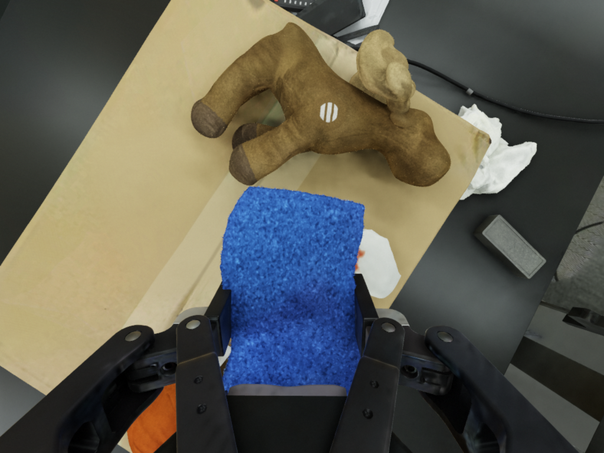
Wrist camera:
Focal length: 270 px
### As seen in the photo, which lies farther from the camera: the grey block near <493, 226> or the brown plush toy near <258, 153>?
The grey block

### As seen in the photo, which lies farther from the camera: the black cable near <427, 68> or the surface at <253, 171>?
The black cable near <427, 68>

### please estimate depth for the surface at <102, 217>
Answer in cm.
27.2 cm

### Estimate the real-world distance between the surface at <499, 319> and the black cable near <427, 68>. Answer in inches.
20.0 in

